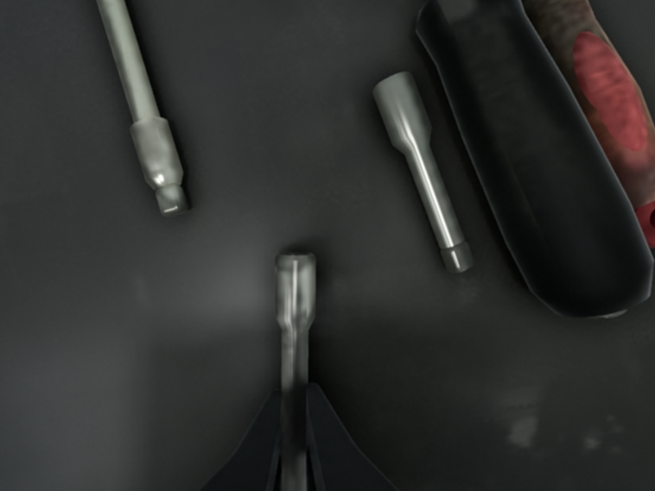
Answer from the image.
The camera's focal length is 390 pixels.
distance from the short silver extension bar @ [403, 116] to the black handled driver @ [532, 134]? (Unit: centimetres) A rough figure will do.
3 cm.
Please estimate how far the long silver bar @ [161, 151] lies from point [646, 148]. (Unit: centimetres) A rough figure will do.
12 cm.
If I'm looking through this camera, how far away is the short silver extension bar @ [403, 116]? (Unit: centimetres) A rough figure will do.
10 cm.
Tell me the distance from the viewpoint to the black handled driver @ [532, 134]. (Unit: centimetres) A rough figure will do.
9 cm.
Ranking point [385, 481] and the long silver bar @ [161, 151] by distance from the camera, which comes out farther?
The long silver bar @ [161, 151].
